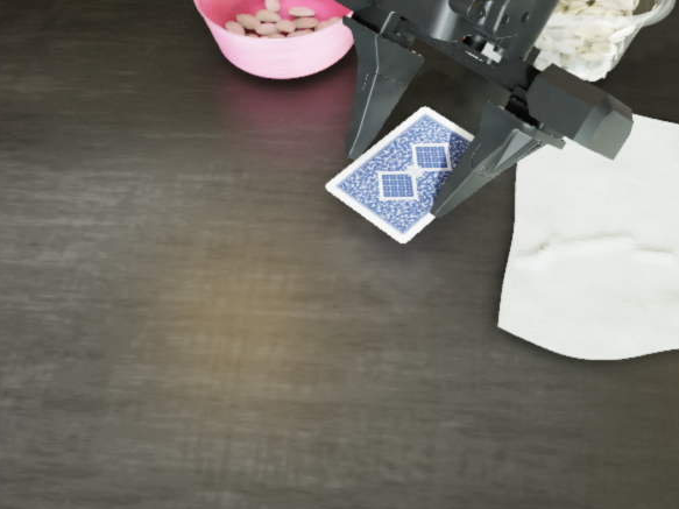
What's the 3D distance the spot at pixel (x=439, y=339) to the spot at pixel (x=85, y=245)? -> The estimated distance from the spot at pixel (x=85, y=245) to the spot at pixel (x=439, y=339) is 21.9cm.
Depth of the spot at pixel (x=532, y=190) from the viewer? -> Measured from the camera, the spot at pixel (x=532, y=190) is 55.5cm away.
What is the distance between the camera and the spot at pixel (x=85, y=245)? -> The photo places the spot at pixel (x=85, y=245) at a depth of 55.3cm.
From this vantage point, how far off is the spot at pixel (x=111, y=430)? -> The spot at pixel (x=111, y=430) lies at roughly 47.9cm from the camera.
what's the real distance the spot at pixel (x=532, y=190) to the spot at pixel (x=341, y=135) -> A string stretched from the spot at pixel (x=532, y=190) to the spot at pixel (x=341, y=135) would measure 12.7cm.
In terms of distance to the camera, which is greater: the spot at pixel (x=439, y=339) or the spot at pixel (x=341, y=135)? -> Out of the spot at pixel (x=439, y=339) and the spot at pixel (x=341, y=135), the one further from the camera is the spot at pixel (x=341, y=135).
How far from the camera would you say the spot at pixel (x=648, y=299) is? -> The distance from the camera to the spot at pixel (x=648, y=299) is 50.5cm.
